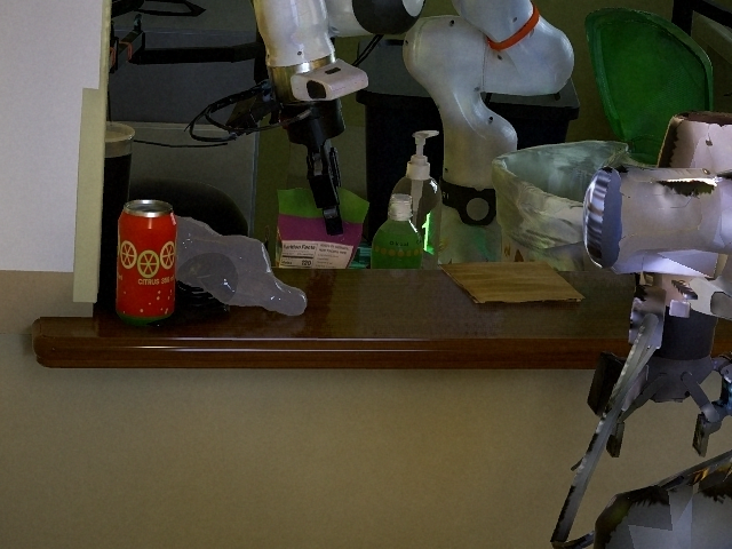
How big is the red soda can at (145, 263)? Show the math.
Actual span ~ 14.4 cm
Edge pixels: (144, 325), (148, 199)
Span in pixels = sqrt((148 - 144)**2 + (325 - 199)**2) = 126 px
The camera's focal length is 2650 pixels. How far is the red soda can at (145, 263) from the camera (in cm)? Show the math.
Depth = focal length * actual span / span in pixels = 2650 * 14.4 / 126 = 302.9 cm
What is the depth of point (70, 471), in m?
3.058
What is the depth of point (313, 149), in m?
3.311
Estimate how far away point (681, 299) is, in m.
2.467
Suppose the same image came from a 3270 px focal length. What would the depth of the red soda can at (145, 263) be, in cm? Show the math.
Depth = focal length * actual span / span in pixels = 3270 * 14.4 / 126 = 373.7 cm
